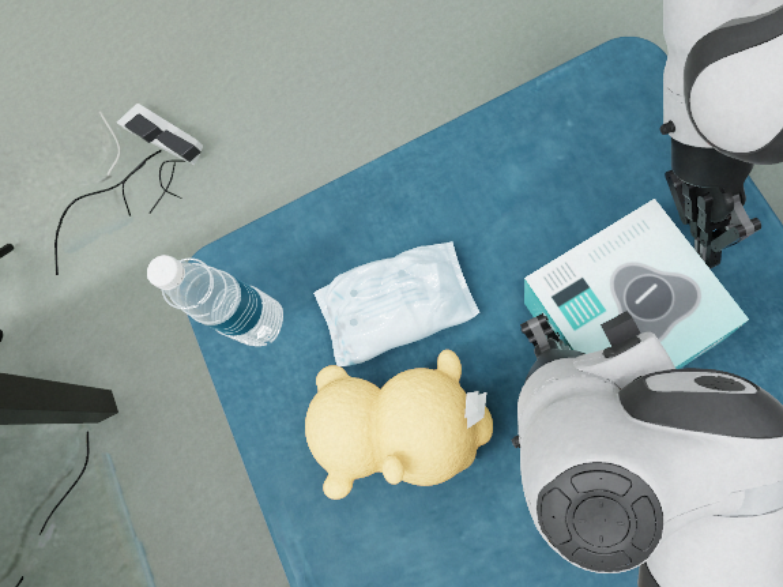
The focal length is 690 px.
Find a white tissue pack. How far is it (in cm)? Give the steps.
Pixel: (406, 296)
Edge pixels: (328, 326), (462, 275)
Size in the image = √((462 − 328)² + (326 − 275)²) = 143 px
Real size ≈ 17.8 cm
Depth = focal length × real size / size in the image = 690 × 17.8 / 143 = 85.9 cm
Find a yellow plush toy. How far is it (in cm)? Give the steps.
Pixel: (430, 440)
Edge pixels: (306, 436), (487, 409)
Size in the image = √((487 − 306)² + (436 − 409)²) = 183 px
Real size ≈ 19.4 cm
Depth = focal length × real size / size in the image = 690 × 19.4 / 183 = 73.1 cm
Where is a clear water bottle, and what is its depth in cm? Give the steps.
Pixel: (253, 313)
Edge pixels: (212, 327), (236, 278)
Size in the image = √((236 − 212)² + (327 − 278)²) = 55 px
Real size ≈ 6.0 cm
Depth = focal length × real size / size in the image = 690 × 6.0 / 55 = 75.3 cm
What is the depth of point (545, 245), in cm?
85.5
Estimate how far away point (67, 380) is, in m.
1.662
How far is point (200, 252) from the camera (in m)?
0.907
